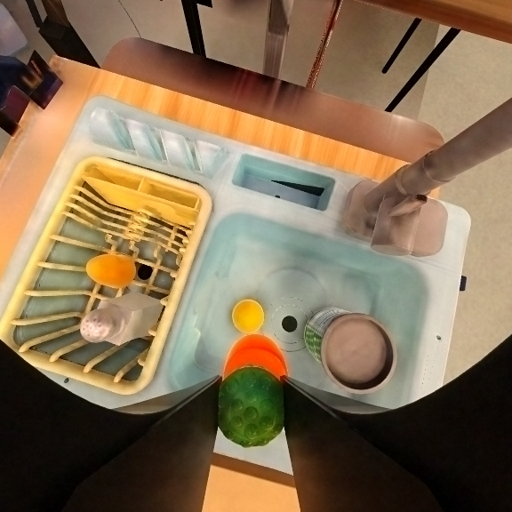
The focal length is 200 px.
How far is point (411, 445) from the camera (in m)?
0.023
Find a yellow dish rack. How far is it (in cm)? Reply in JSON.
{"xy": [137, 187], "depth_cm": 21.5}
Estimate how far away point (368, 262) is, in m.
0.214
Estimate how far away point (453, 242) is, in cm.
19.2
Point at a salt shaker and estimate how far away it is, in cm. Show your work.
Location: (128, 324)
Opposite edges: (80, 331), (162, 307)
Apparent size = √((162 − 80)² + (331 − 307)²) = 85 px
True size ≈ 7.6 cm
Depth = focal length × true size ÷ apparent size = 200 × 7.6 ÷ 85 = 17.9 cm
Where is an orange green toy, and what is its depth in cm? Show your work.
Location: (241, 385)
Opposite edges: (219, 388), (283, 393)
Apparent size = √((283 − 219)² + (393 − 388)²) = 64 px
True size ≈ 2.8 cm
Depth = focal length × true size ÷ apparent size = 200 × 2.8 ÷ 64 = 8.8 cm
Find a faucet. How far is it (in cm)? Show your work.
Location: (394, 241)
Opposite edges: (387, 255), (405, 197)
Apparent size = √((405 − 387)² + (255 − 197)²) = 61 px
True size ≈ 4.2 cm
Depth = focal length × true size ÷ apparent size = 200 × 4.2 ÷ 61 = 13.8 cm
